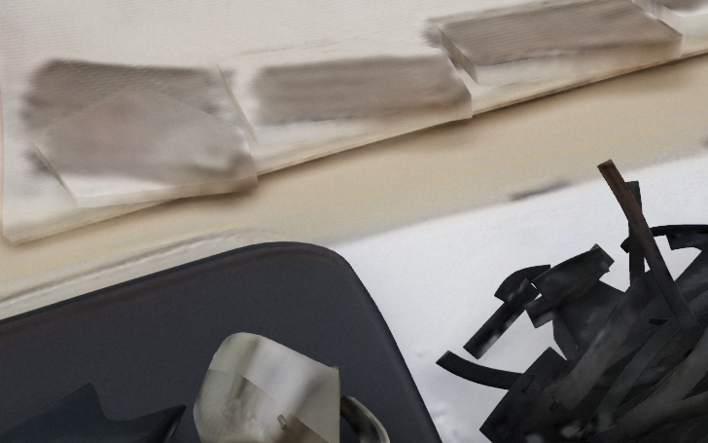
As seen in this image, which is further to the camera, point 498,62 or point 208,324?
point 498,62

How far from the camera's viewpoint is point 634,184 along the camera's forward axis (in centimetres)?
69.7

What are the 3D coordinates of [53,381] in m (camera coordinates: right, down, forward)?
(-0.163, 0.087, 0.734)

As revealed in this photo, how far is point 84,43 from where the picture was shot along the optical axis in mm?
1165

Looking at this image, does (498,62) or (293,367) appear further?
(498,62)

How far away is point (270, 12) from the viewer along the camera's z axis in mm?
1160

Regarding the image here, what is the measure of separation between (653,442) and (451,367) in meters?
0.132

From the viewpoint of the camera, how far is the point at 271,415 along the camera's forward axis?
1.985 ft

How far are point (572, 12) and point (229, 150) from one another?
0.296m

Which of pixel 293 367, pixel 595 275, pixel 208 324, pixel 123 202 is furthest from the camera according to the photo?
pixel 123 202

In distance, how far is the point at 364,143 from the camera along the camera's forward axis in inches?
37.48

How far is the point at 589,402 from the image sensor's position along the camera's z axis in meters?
0.664

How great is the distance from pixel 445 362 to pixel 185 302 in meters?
0.158

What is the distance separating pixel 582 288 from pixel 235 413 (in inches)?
8.65

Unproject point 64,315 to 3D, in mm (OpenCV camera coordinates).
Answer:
(-169, 55, 786)

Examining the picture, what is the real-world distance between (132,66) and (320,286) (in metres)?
0.417

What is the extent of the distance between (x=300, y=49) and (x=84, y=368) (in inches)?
15.45

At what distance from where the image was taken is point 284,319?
2.442 ft

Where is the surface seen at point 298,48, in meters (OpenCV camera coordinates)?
(-0.044, -0.137, 1.052)

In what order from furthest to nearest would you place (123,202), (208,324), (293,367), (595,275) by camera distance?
(123,202), (208,324), (595,275), (293,367)

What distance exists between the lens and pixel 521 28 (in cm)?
102.3

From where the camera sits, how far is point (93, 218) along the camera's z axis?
91.9 centimetres

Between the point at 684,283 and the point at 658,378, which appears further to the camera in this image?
the point at 684,283
